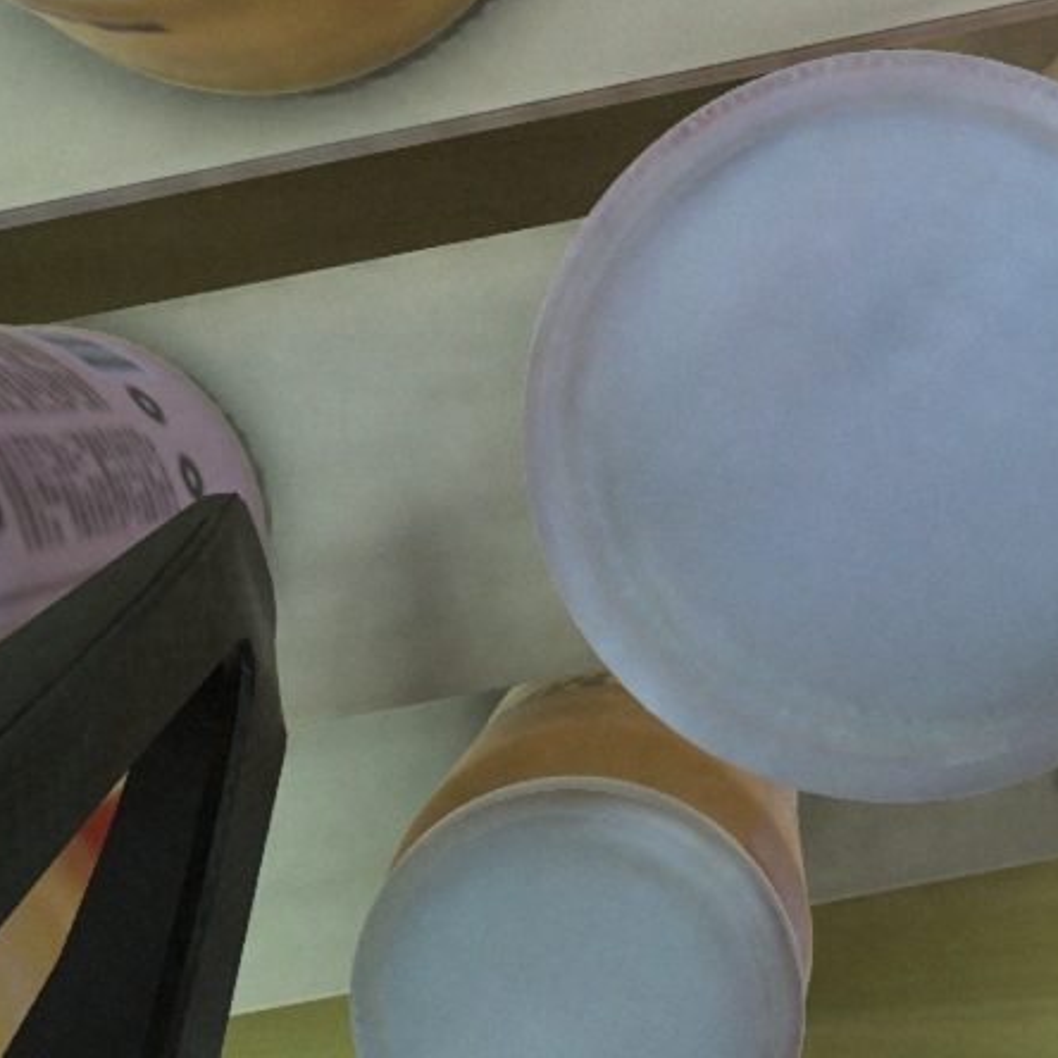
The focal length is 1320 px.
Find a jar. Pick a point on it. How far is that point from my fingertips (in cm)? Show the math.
Where the fingertips would meet: at (791, 560), depth ≈ 11.0 cm
Jar: at (971, 549), depth ≈ 10.6 cm
Ahead = object depth - fingertip depth = 10.6 - 11.0 = -0.4 cm
Right of the fingertips ≈ 1.4 cm
Down from the fingertips ≈ -0.1 cm
Distance = sqrt(ahead^2 + right^2 + down^2) = sqrt((-0.4)^2 + 1.4^2 + (-0.1)^2) = 1.5 cm
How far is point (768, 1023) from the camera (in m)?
0.173
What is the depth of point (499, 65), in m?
0.135
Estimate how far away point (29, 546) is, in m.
0.135
